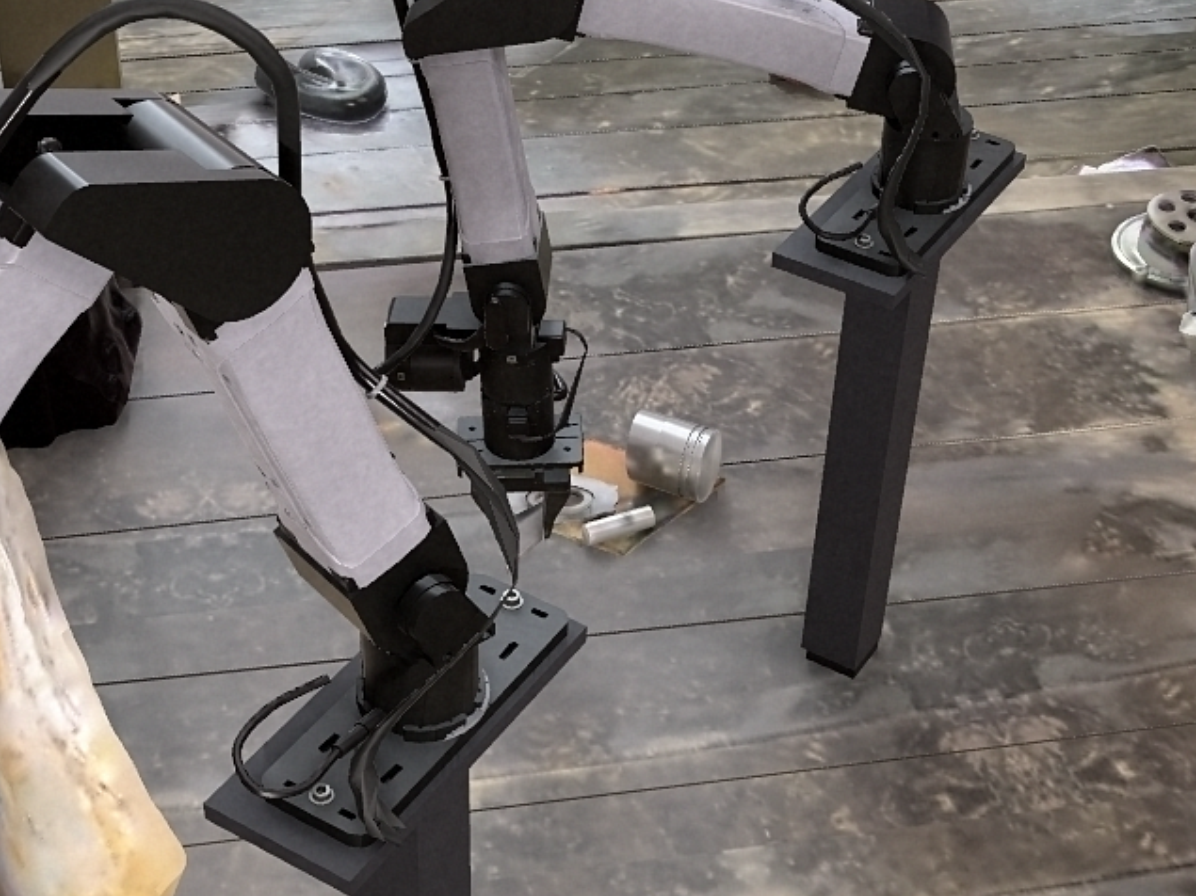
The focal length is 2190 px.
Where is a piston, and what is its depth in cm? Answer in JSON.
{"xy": [656, 447], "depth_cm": 198.8}
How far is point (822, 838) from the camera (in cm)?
171.3
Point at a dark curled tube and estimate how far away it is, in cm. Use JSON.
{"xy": [341, 91], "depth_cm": 284.7}
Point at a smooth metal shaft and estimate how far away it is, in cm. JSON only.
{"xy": [620, 522], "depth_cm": 196.6}
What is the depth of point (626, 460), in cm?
200.1
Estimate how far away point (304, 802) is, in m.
1.12
